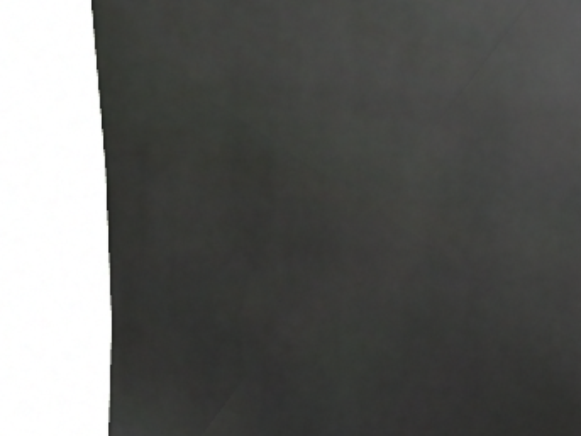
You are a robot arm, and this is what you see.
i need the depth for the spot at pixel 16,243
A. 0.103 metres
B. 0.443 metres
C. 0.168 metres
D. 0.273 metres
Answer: A
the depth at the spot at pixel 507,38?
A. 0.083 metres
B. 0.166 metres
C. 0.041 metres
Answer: B
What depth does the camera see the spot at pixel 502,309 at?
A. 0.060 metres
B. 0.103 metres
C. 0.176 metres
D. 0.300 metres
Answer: C
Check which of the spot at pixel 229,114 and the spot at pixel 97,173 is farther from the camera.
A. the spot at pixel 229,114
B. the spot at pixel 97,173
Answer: A
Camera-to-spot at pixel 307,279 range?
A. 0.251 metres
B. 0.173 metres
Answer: B
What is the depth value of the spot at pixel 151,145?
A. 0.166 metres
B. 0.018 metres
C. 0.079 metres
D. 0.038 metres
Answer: A
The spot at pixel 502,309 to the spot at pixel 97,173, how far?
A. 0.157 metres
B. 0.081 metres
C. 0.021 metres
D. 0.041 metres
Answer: B
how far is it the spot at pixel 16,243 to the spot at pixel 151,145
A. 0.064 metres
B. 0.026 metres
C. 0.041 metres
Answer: A
